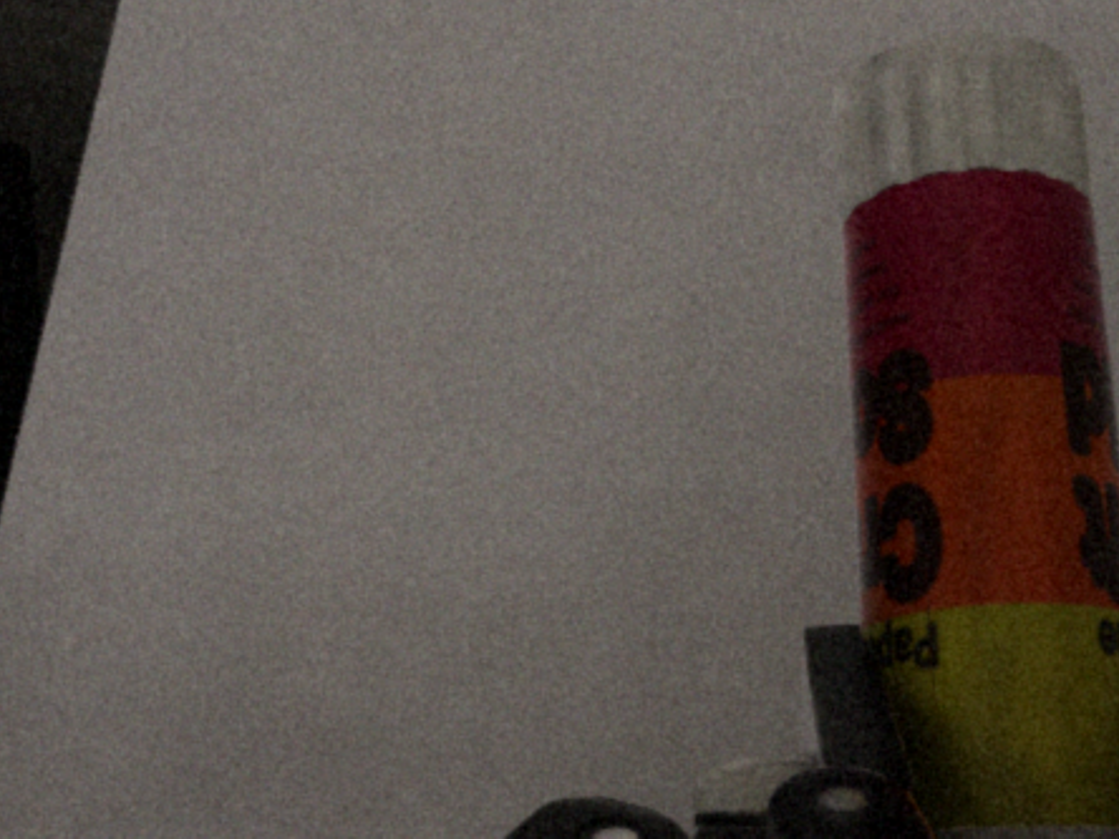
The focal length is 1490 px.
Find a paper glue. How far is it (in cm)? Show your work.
Pixel: (974, 366)
Edges: (936, 35), (1022, 826)
Size in the image = sqrt((1022 - 936)^2 + (826 - 35)^2) = 796 px
True size ≈ 8.5 cm
Distance = focal length * true size / size in the image = 1490 * 8.5 / 796 = 15.9 cm
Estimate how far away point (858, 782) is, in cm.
12.1
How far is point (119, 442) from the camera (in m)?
0.290
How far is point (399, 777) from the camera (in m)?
0.287
